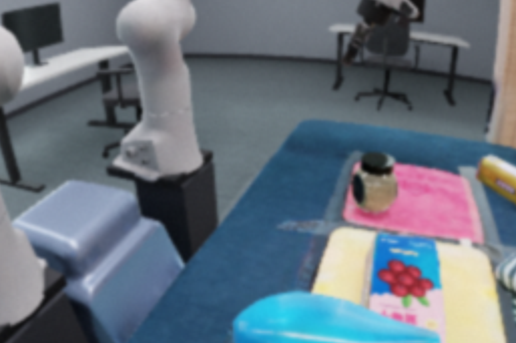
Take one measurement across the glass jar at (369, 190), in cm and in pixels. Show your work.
Real size ≈ 8.7 cm
Endpoints: (351, 190), (397, 190)
Size in pixels = 397 - 351 = 46 px
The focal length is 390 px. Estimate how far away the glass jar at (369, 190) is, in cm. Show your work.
Depth = focal length · real size / size in pixels = 390 · 8.7 / 46 = 73.8 cm
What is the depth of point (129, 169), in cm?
85.1
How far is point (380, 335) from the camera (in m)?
0.081
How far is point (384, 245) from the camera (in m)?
0.551
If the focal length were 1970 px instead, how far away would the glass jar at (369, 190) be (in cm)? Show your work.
Depth = focal length · real size / size in pixels = 1970 · 8.7 / 46 = 372.6 cm
